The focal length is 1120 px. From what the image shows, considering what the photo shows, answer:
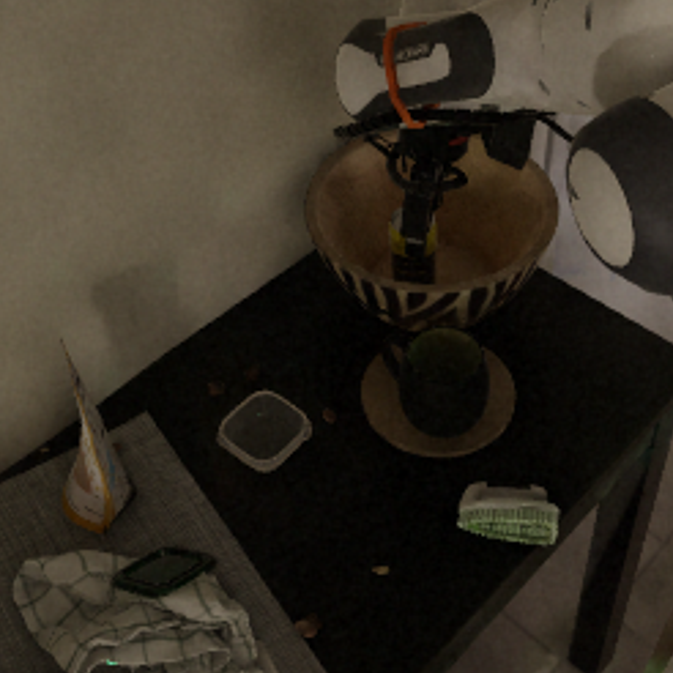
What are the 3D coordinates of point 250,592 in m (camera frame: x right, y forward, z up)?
(-0.088, 1.187, -0.258)

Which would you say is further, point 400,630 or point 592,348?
point 592,348

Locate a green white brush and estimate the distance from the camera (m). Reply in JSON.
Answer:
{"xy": [504, 504], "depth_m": 1.207}

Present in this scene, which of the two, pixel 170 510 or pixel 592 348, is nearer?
pixel 170 510

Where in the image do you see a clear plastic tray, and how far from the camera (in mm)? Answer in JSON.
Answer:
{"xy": [258, 425], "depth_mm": 1333}

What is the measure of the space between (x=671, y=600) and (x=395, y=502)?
936 mm

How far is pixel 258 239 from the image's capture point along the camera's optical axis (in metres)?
1.431

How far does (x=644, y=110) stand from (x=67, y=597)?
2.685ft

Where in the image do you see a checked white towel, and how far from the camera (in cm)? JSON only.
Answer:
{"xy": [195, 641], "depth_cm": 110.4}

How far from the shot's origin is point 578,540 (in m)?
2.077

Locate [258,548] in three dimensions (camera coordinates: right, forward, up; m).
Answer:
(-0.082, 1.224, -0.221)

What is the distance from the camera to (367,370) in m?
1.373

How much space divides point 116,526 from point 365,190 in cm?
52.6

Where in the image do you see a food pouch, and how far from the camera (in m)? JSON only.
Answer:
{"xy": [99, 469], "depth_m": 1.142}

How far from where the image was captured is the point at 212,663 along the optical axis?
44.14 inches

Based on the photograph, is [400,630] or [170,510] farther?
[170,510]

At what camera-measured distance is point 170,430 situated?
133.4 centimetres

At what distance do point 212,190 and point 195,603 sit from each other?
0.473 metres

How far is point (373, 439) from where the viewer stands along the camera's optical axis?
131.5cm

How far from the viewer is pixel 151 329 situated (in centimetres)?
137.3

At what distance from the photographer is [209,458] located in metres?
1.306
